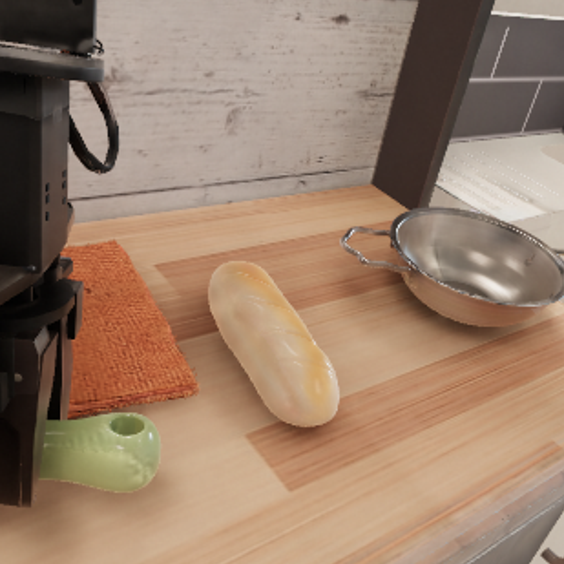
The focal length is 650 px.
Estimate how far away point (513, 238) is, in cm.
37.0
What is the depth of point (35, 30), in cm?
13.3
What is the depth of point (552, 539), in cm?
53.3
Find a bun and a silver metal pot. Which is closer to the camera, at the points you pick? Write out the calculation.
Bun: pixel (276, 351), depth ≈ 24.6 cm
Silver metal pot: pixel (479, 260), depth ≈ 37.7 cm
Comparison: 24.6 < 37.7
Answer: bun
